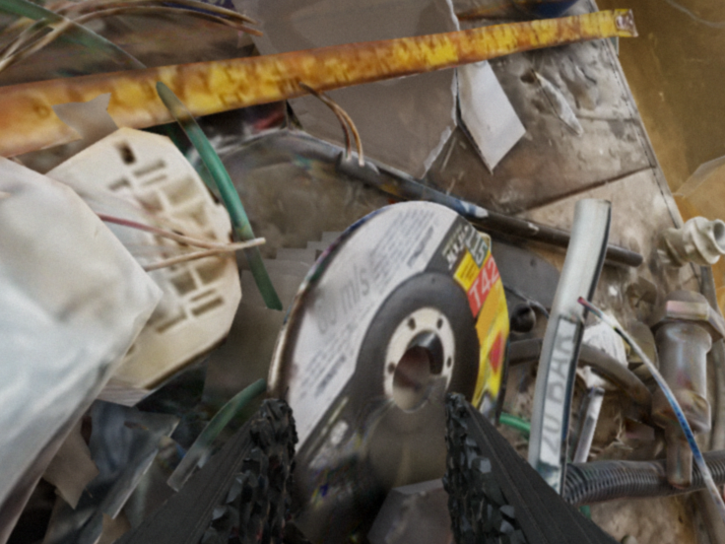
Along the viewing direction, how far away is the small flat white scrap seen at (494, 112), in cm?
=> Close to 26.9 centimetres.
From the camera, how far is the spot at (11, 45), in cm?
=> About 13.9 centimetres from the camera.
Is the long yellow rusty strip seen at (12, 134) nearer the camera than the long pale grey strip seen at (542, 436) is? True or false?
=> true
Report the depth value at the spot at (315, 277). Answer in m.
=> About 0.126 metres from the camera.
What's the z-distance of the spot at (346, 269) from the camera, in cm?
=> That's 13.2 centimetres.
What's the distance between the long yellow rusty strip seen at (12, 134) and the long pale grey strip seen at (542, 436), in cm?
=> Just about 18.5 centimetres.
